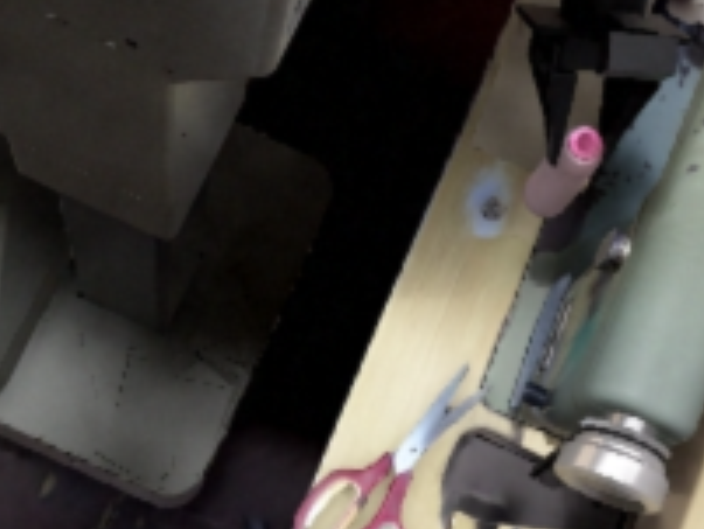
Tell me the distance from the viewpoint to the pink handled scissors at (439, 418). (in meters) Leave out the unit.
1.146

Depth reading at the pink thread spool at (583, 152), in meters? Leave out the unit.
0.898

how far away is the surface at (551, 166) from the camera in this shot
(in meters) Leave out the unit.
0.927

Give me the range from the camera to the surface at (215, 404). (in meters) Leave out the unit.
1.705

